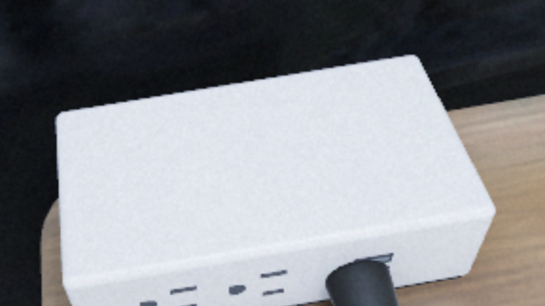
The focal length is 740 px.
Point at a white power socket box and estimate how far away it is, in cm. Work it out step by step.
Pixel: (163, 238)
Edges: (68, 296), (488, 228)
Apparent span = √((488 - 68)² + (296 - 228)²) = 425 px
Physical span ≈ 13.6 cm
Depth = focal length · physical span / apparent span = 740 · 13.6 / 425 = 23.7 cm
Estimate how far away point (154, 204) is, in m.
0.24
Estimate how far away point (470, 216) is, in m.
0.23
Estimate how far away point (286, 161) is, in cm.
25.0
